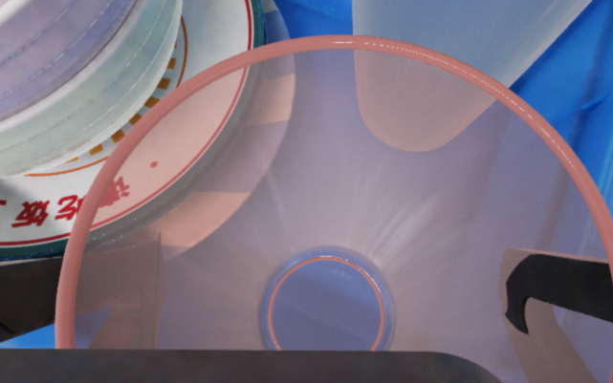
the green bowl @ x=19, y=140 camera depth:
144 mm.
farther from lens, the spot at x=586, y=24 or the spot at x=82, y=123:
The spot at x=586, y=24.
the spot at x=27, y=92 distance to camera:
131 mm.
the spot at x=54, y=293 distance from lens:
65 mm.
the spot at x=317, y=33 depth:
255 mm.
